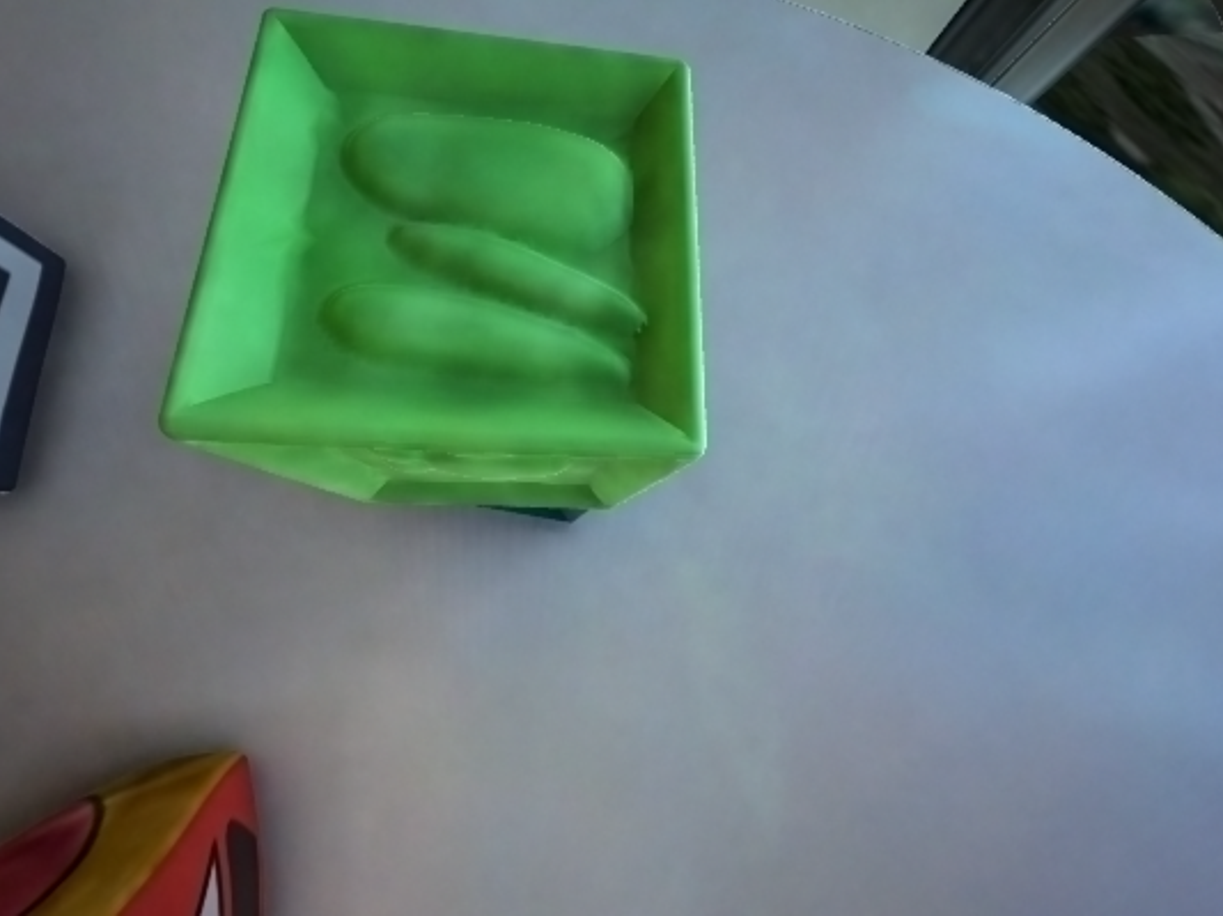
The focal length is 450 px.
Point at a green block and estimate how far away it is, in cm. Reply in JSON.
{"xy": [508, 207], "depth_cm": 5.2}
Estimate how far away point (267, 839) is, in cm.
12.7
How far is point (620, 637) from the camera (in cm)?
14.7
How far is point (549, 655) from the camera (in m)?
0.14
